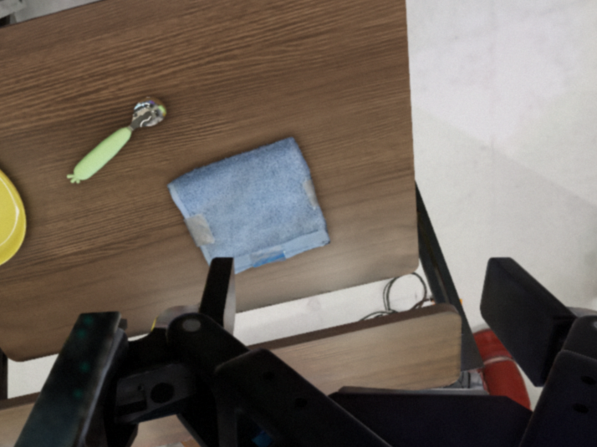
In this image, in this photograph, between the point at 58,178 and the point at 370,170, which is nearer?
the point at 58,178

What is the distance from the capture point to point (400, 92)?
565mm

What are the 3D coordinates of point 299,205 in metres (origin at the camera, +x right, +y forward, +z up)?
(0.001, 0.616, 0.022)

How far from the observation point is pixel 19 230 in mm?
569

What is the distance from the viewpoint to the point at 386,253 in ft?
2.266

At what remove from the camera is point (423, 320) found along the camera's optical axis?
1.908 feet

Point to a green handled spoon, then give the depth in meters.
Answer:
(141, 115), 0.522 meters

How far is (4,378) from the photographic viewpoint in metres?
0.670

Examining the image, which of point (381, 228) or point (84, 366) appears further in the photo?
point (381, 228)

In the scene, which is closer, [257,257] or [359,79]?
[359,79]

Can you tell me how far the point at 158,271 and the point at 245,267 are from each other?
0.120m

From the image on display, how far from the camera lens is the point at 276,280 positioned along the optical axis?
68.6 cm

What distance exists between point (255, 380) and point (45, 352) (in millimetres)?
726

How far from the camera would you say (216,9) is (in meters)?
0.482

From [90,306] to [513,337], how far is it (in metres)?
0.630

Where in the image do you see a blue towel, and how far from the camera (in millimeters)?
(262, 213), 613 millimeters

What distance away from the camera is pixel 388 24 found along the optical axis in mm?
522

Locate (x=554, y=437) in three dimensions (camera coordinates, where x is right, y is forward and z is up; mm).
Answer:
(41, 82, -34)

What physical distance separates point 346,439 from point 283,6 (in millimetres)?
488
